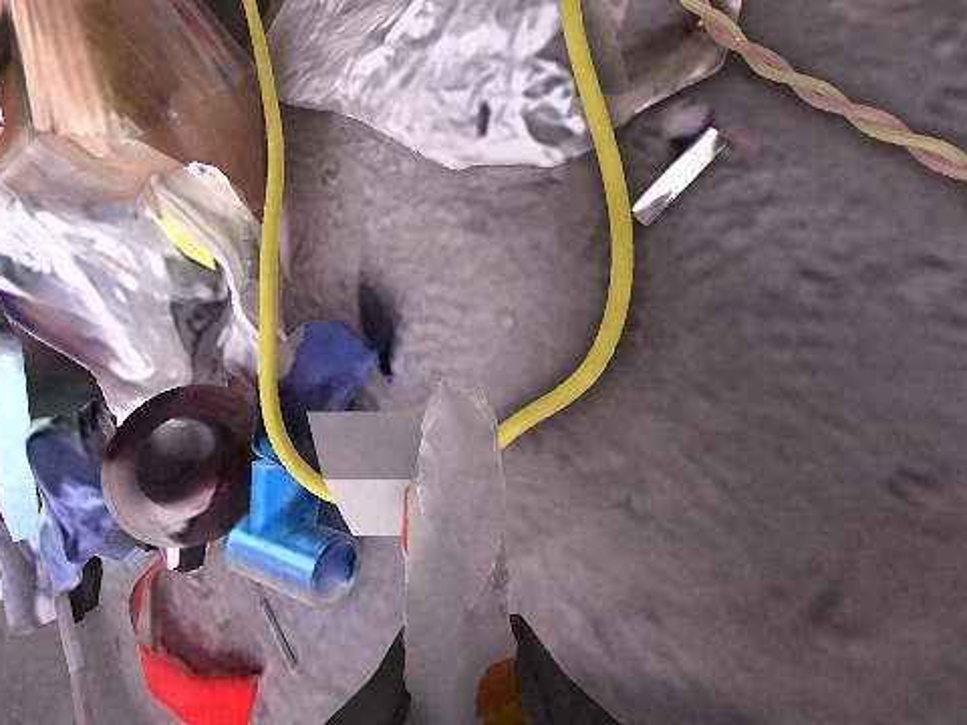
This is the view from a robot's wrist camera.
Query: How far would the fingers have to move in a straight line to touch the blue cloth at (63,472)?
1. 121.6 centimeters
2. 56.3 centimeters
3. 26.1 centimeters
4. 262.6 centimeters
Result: 3.
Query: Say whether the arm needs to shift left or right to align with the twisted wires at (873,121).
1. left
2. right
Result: 2.
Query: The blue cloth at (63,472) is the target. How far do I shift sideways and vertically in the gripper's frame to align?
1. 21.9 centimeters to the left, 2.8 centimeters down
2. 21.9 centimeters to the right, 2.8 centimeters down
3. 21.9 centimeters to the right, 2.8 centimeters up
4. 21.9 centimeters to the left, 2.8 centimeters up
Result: 4.
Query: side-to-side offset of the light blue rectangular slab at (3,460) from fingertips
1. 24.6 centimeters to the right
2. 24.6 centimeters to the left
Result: 2.
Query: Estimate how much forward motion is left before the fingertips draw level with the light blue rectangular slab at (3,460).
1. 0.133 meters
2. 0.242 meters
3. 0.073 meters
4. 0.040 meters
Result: 1.
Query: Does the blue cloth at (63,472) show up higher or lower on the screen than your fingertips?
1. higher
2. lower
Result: 1.
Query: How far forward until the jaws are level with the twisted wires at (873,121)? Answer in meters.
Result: 0.011 meters
